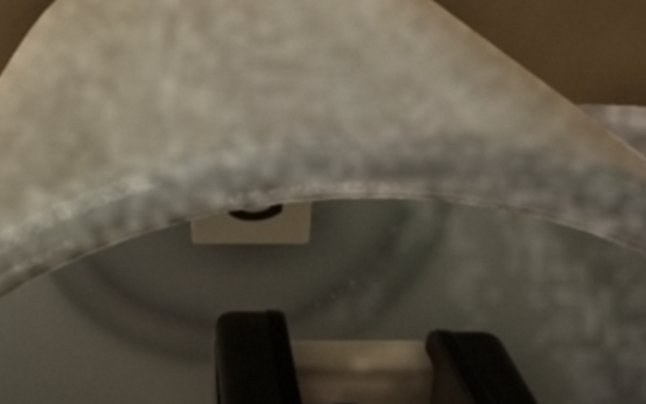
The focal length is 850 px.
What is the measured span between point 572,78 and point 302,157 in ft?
0.393

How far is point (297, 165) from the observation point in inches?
1.78

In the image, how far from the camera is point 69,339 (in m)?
0.135

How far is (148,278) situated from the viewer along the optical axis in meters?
0.151

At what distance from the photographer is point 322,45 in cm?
6.2

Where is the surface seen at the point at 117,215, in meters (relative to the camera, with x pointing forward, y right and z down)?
(0.044, -0.011, 0.001)

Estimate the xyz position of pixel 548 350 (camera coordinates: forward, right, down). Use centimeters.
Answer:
(11.3, 2.7, 1.8)

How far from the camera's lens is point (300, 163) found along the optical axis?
4.5cm

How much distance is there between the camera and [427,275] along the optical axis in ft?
0.488

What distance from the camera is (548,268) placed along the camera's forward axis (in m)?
0.113

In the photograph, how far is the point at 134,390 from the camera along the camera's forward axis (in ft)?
0.454

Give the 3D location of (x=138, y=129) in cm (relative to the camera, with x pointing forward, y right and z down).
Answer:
(5.0, -1.1, -0.4)

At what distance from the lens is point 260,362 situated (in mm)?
82

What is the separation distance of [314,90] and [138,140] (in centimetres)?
1.1
